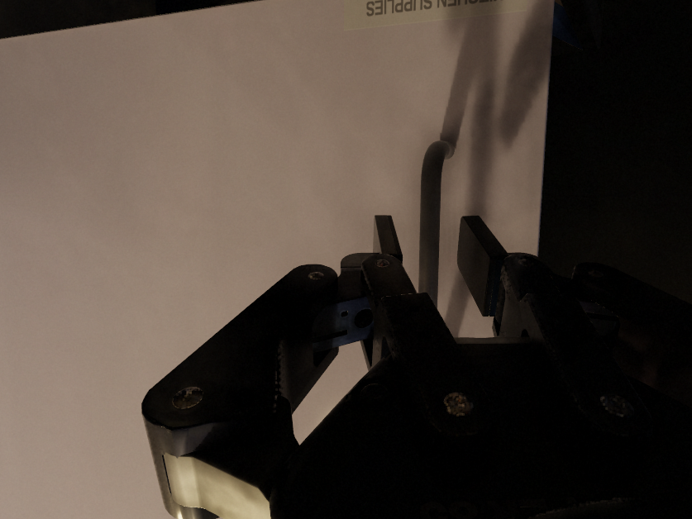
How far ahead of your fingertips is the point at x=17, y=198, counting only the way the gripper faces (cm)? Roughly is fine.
approx. 14 cm
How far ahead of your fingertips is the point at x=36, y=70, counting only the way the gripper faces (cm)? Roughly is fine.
approx. 15 cm
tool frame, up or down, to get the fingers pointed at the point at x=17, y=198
down
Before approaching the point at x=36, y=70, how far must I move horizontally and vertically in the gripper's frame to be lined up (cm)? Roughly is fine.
left: 23 cm, up: 5 cm
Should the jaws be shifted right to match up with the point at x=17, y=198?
nope
